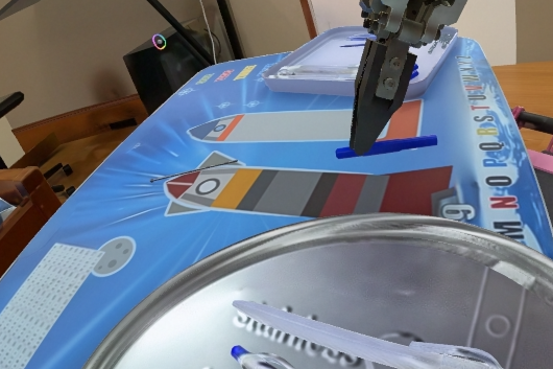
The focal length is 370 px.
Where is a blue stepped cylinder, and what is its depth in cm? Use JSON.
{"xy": [408, 143], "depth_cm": 19.2}
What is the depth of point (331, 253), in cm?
19.7
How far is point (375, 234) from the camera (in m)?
0.195
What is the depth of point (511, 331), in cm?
13.0
